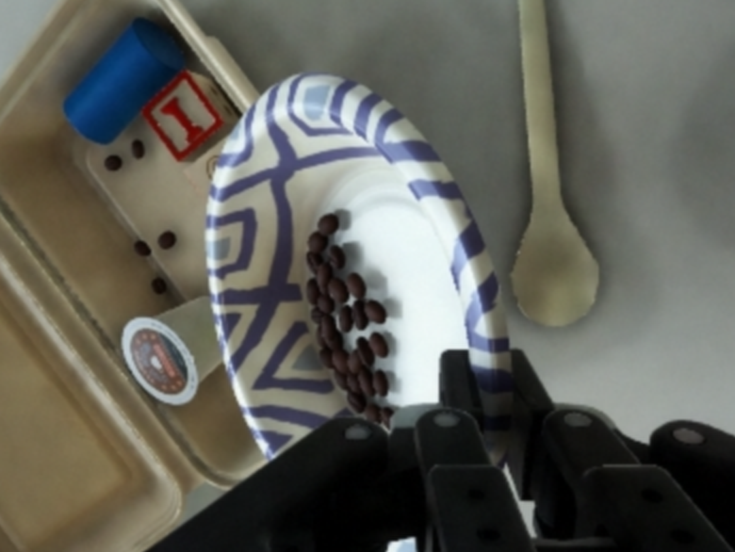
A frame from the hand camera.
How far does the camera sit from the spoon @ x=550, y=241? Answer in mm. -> Roughly 295 mm
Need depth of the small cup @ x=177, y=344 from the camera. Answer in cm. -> Roughly 30.7 cm
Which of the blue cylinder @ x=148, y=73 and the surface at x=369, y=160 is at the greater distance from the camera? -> The blue cylinder @ x=148, y=73
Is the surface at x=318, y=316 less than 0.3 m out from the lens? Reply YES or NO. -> YES
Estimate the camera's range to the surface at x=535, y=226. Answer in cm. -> Roughly 29.2 cm
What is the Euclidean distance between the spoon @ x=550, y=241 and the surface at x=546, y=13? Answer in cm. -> Roughly 9.6 cm
